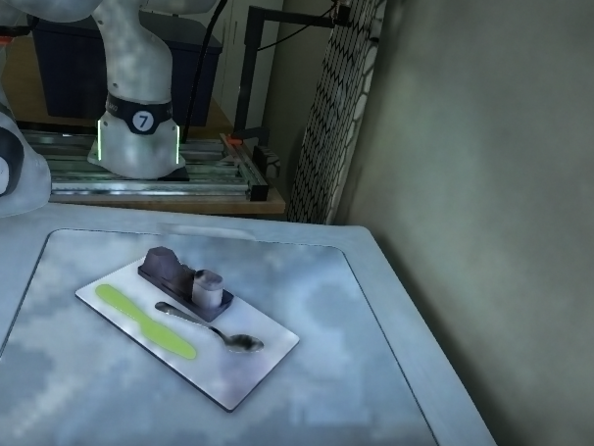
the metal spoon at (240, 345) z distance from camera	554 mm
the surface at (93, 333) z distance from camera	533 mm
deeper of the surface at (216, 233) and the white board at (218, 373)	the surface at (216, 233)
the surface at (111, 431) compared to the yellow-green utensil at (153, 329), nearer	the surface at (111, 431)
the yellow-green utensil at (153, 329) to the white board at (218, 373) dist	104 mm
